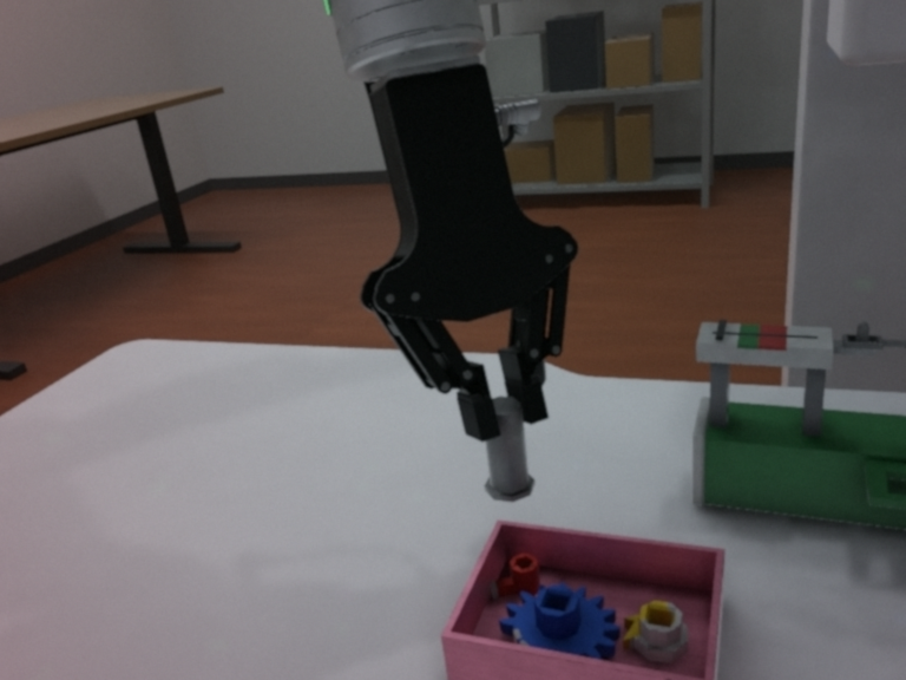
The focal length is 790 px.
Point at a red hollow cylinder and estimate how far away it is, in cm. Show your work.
Position in the image: (523, 569)
Opposite edges: (513, 557), (516, 594)
Size in the image = sqrt((516 - 513)**2 + (594 - 557)**2) = 37 px
Physical size ~ 1.6 cm
Distance = focal length * physical size / size in the image = 790 * 1.6 / 37 = 34.2 cm
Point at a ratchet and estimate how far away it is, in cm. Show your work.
Position in the image: (658, 640)
Opposite edges: (655, 601), (655, 660)
Size in the image = 660 - 601 = 59 px
Physical size ~ 2.2 cm
Distance = focal length * physical size / size in the image = 790 * 2.2 / 59 = 29.5 cm
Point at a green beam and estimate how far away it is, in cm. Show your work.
Position in the image: (834, 468)
Opposite edges: (795, 515), (808, 327)
Size in the image = sqrt((808 - 795)**2 + (515 - 327)**2) = 188 px
Physical size ~ 9.1 cm
Distance = focal length * physical size / size in the image = 790 * 9.1 / 188 = 38.2 cm
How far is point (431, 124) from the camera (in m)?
0.299
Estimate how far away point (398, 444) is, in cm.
48.7
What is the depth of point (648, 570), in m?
0.344
